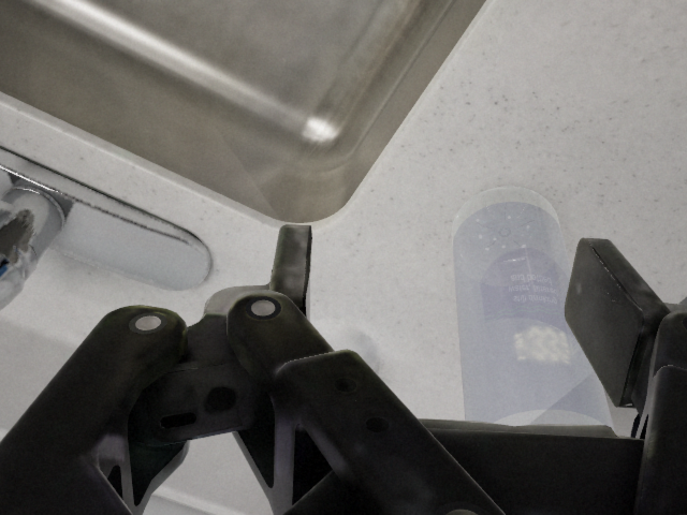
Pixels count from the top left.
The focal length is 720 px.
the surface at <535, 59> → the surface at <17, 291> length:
349 millimetres
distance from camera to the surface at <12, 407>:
550 millimetres
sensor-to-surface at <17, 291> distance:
457 millimetres
